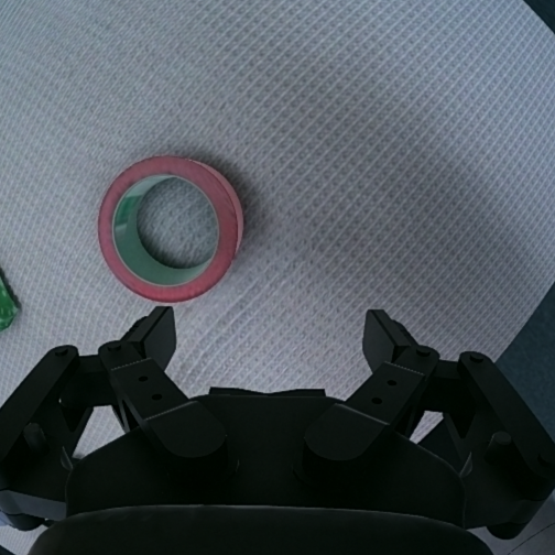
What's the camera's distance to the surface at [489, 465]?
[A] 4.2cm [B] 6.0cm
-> B
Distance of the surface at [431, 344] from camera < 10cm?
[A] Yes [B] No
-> B
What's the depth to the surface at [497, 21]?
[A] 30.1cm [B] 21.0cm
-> B
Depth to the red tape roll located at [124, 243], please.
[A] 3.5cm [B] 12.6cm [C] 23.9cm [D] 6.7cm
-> C
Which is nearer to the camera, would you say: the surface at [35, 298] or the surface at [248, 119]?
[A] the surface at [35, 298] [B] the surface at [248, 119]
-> B
